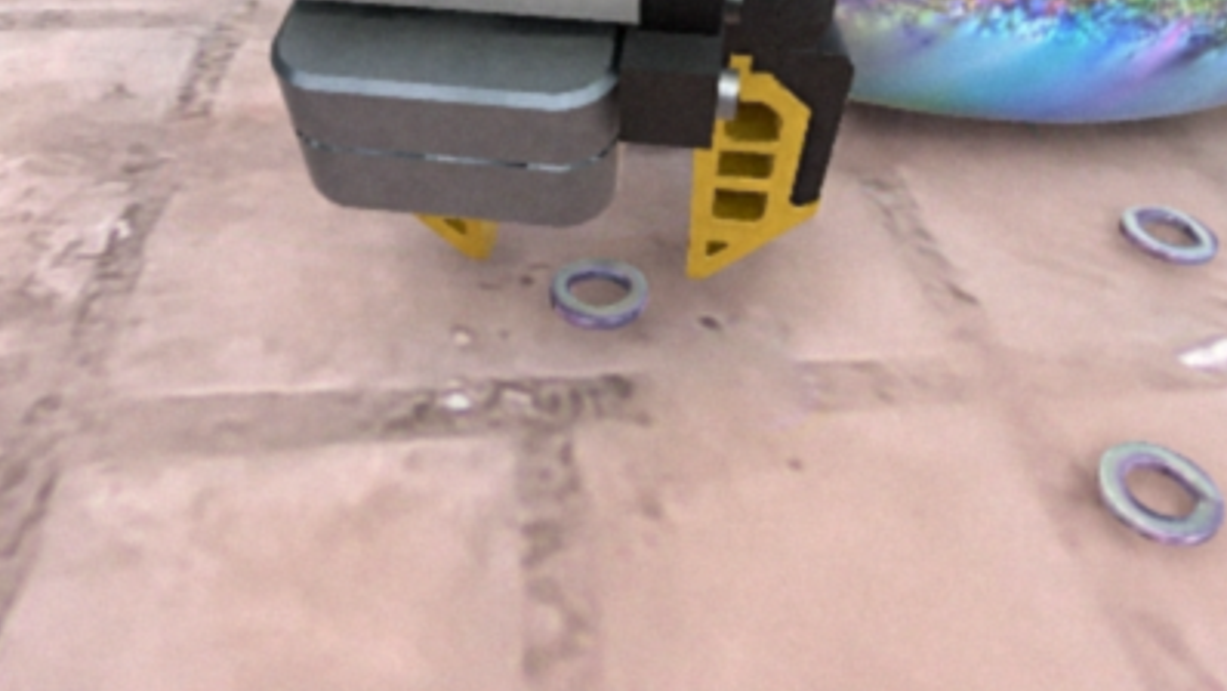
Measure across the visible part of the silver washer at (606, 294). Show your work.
Real size ~ 2.3 cm
Edges: (548, 294), (646, 294)
Apparent size = 646 - 548 = 98 px
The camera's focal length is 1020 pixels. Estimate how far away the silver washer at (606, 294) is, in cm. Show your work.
Depth = focal length * real size / apparent size = 1020 * 2.3 / 98 = 23.9 cm
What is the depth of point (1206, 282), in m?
0.252
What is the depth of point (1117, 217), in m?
0.274
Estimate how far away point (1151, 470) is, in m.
0.202
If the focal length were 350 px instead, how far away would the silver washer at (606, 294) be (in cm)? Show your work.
Depth = focal length * real size / apparent size = 350 * 2.3 / 98 = 8.2 cm
